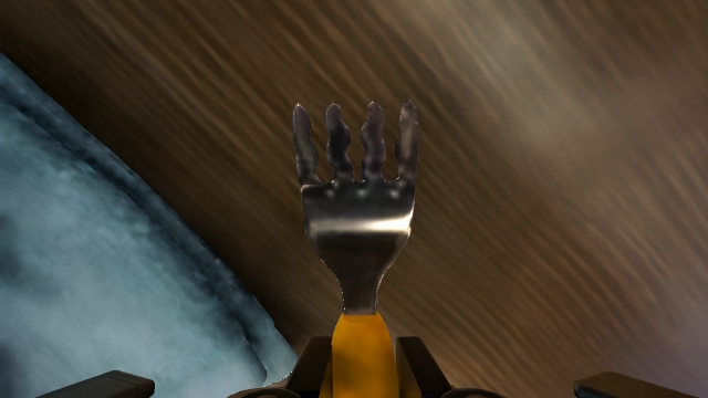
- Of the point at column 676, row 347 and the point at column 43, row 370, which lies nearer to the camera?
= point at column 43, row 370
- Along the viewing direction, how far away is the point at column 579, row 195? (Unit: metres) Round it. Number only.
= 0.13
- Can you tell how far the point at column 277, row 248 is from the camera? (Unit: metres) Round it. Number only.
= 0.14
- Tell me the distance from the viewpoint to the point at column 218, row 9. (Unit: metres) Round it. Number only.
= 0.11
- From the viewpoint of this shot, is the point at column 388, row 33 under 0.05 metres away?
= no
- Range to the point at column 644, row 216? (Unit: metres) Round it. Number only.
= 0.13
